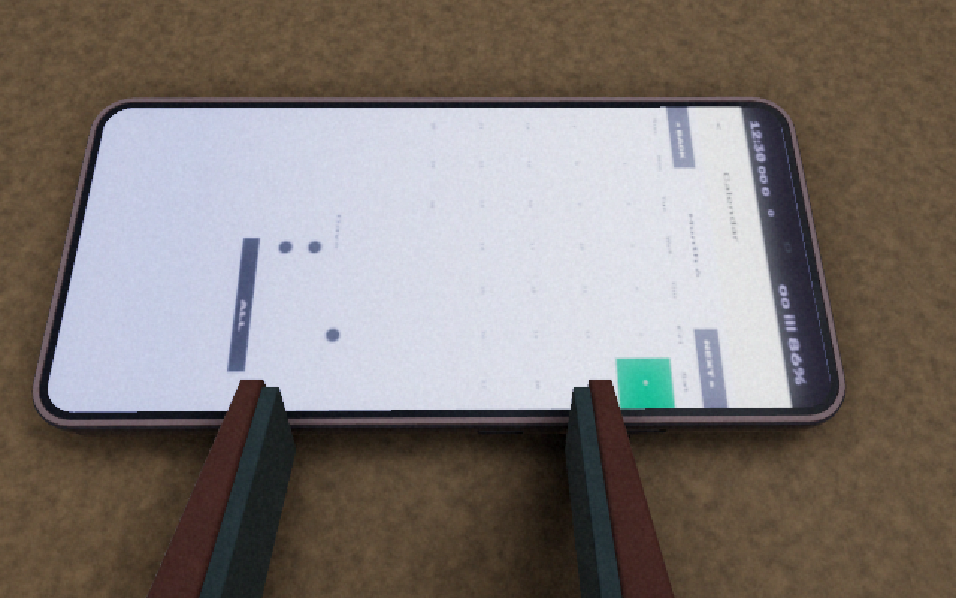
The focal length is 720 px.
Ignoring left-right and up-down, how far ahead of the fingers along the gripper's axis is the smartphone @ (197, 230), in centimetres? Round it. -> Approx. 4 centimetres
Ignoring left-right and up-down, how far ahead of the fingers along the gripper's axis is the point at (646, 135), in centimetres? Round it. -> Approx. 6 centimetres
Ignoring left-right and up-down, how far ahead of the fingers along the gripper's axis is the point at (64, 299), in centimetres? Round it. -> Approx. 2 centimetres
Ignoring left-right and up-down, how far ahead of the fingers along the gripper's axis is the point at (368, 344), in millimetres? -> Approx. 12 millimetres
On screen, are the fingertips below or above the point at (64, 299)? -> Below
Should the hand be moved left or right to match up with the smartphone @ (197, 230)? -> Left
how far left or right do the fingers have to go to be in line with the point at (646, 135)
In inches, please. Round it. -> Right by 2 inches
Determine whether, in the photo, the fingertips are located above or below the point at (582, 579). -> Above
